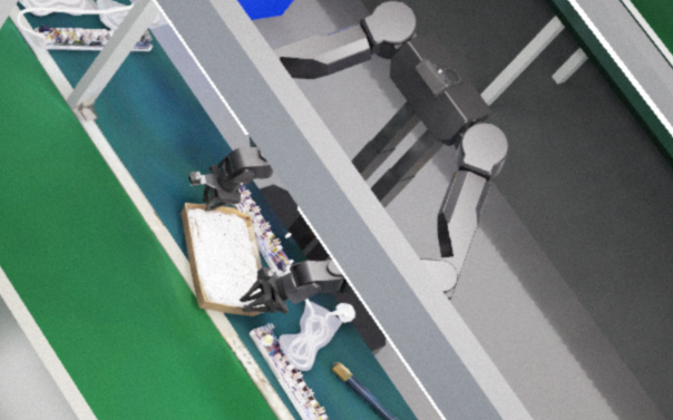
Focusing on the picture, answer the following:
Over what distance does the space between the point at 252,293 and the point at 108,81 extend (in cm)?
68.5

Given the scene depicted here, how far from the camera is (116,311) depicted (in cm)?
424.7

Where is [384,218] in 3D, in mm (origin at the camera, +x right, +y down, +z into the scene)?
(79, 15, 2990)

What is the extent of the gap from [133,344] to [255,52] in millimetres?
1333

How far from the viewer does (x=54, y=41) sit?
15.201 ft

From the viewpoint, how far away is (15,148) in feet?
14.354

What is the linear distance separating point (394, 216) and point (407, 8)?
162.9cm

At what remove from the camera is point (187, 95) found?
15.813 ft

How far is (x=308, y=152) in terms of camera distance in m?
3.005

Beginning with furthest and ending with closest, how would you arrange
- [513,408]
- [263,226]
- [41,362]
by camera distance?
[263,226], [41,362], [513,408]

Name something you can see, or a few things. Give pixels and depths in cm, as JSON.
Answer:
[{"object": "shallow open-top box", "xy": [194, 269], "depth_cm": 442.6}, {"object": "white cable coil", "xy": [319, 318], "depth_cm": 455.2}, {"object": "power strip", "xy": [77, 38], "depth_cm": 467.9}]

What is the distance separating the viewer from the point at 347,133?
6.297 m

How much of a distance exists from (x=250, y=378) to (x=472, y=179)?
29.07 inches

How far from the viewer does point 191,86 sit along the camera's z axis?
599.9cm

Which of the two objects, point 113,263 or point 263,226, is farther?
point 263,226

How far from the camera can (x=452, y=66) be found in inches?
181.65

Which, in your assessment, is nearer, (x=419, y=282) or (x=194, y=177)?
(x=419, y=282)

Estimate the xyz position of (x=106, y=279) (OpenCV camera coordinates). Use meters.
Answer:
(-0.541, 0.163, 4.289)
